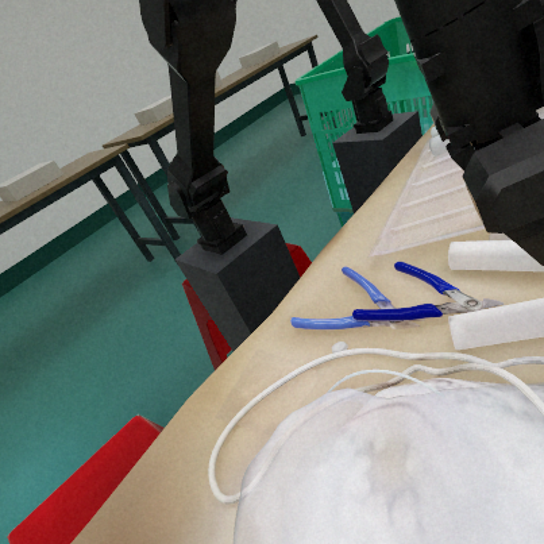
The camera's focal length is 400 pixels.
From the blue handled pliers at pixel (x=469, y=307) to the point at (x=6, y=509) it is 5.8ft.
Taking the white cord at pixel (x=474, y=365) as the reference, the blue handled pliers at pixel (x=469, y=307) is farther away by 0.2ft.
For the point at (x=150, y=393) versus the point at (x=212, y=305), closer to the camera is the point at (x=212, y=305).
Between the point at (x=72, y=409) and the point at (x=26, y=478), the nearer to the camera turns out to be the point at (x=26, y=478).
